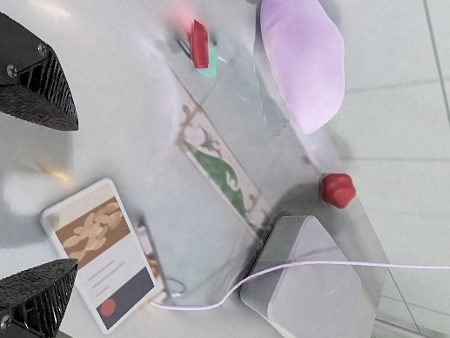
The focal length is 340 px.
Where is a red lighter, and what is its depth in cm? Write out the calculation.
Position in the image: (198, 57)
Opposite edges: (201, 24), (201, 68)
Span in the image = 68 - 24 = 44 px
True span ≈ 6.2 cm
Distance from the camera = focal length × true span / span in the image = 340 × 6.2 / 44 = 47.9 cm
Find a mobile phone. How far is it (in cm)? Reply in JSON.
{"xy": [96, 222], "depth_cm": 37.0}
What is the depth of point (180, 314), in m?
0.464
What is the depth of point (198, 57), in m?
0.469
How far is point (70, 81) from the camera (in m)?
0.359
